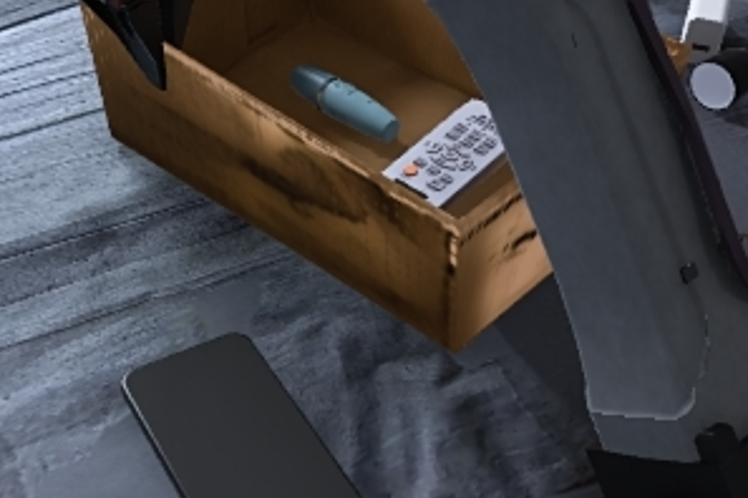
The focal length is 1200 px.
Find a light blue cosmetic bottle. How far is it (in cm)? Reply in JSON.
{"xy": [374, 124], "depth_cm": 79.6}
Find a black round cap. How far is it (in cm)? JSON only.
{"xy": [734, 81], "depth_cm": 81.5}
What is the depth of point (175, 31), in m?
0.711
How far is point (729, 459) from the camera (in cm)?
40.0
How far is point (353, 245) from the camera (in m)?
0.679
